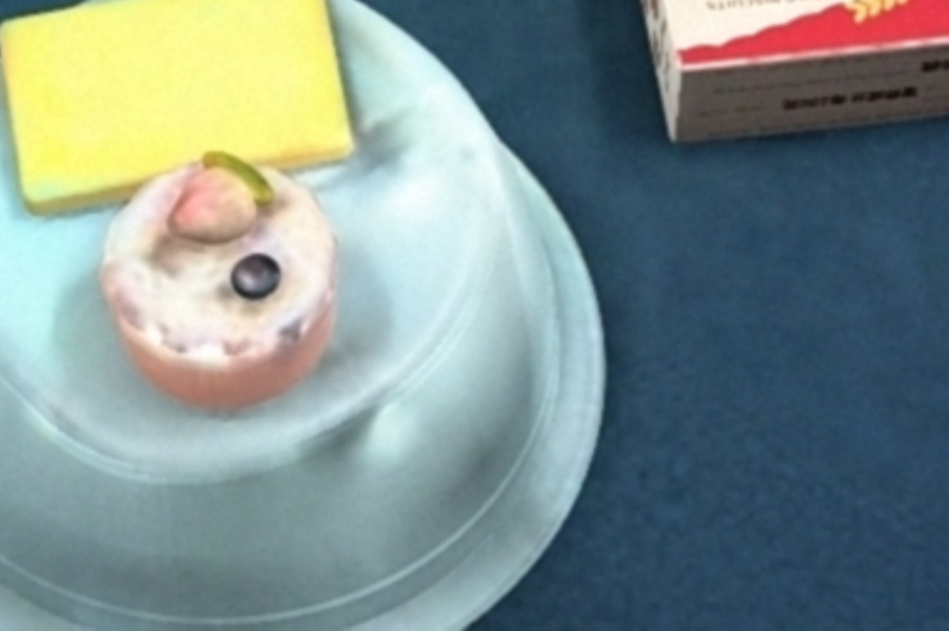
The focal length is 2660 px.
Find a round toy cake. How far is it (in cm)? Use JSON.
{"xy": [217, 321], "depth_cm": 75.5}
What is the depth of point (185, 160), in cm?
81.9
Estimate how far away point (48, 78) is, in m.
0.84
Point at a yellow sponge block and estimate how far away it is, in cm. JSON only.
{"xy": [100, 93], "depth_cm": 83.5}
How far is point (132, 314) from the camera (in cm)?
75.9
